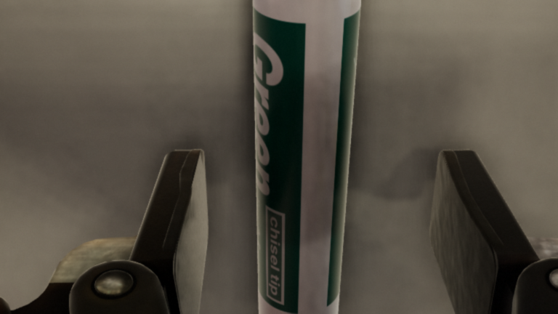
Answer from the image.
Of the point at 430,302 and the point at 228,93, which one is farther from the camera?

the point at 430,302

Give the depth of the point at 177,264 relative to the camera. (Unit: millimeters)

98 millimetres

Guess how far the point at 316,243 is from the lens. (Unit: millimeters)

128 millimetres

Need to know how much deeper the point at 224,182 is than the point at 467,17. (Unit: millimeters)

20 millimetres

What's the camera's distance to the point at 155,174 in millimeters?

141 millimetres

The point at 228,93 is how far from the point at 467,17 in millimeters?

47 millimetres

